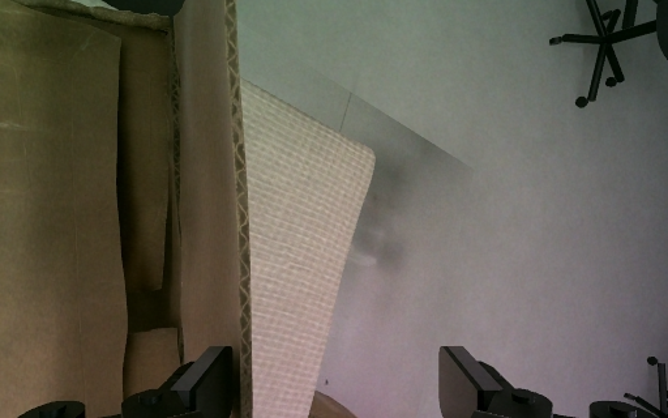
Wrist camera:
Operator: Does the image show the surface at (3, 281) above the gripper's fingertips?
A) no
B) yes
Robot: B)
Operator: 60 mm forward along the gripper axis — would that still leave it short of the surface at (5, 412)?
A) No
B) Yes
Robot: B)
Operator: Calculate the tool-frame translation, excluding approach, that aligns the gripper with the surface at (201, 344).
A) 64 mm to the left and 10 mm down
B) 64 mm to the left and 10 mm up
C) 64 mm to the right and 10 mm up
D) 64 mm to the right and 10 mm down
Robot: A)
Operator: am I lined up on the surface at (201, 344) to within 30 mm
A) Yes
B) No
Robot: B)
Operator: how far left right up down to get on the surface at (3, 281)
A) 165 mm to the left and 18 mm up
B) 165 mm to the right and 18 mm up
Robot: A)
